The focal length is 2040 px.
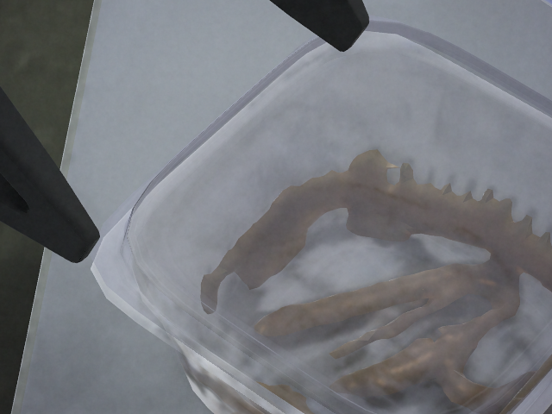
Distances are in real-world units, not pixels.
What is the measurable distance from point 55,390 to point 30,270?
114.3 cm

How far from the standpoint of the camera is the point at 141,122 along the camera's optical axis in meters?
0.622

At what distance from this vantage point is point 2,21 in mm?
1878

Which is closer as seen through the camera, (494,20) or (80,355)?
(80,355)

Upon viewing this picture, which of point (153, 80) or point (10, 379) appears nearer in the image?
point (153, 80)

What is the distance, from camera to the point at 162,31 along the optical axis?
64.8 centimetres

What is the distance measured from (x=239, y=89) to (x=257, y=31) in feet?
0.086

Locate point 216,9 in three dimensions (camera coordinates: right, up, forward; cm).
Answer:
(-1.9, 6.3, 65.6)

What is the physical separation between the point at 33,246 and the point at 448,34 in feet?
3.571

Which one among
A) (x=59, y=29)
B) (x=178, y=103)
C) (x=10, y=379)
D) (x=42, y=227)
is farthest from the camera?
(x=59, y=29)

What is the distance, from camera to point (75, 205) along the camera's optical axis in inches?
16.72

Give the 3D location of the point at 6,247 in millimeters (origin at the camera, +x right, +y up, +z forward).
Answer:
(-225, -34, 1704)

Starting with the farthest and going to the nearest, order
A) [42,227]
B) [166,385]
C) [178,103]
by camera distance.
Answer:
[178,103]
[166,385]
[42,227]

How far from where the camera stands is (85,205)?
59.9 centimetres

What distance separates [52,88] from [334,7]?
1369mm

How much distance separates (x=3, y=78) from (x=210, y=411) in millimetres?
1309

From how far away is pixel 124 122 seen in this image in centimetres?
62.2

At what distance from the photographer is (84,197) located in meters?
0.601

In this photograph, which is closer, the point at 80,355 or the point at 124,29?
the point at 80,355

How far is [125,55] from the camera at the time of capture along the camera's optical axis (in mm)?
640

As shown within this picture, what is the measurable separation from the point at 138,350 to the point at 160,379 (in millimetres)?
12

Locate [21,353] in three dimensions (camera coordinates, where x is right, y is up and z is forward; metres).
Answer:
(-0.203, -0.117, 1.634)

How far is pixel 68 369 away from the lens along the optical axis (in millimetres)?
561
